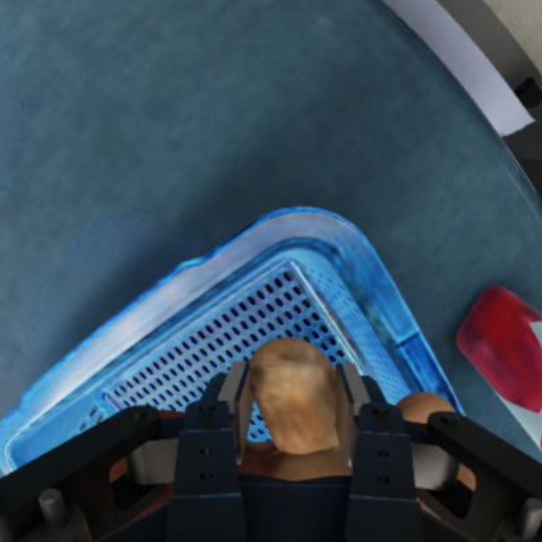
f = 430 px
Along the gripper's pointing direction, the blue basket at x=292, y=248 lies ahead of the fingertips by 48 mm.
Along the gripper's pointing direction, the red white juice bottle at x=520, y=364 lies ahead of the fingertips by 82 mm.
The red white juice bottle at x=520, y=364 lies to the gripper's right.
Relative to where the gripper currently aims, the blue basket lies 1 mm to the left and 48 mm up.
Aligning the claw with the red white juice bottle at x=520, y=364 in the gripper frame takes 140 mm to the right and 19 mm down.
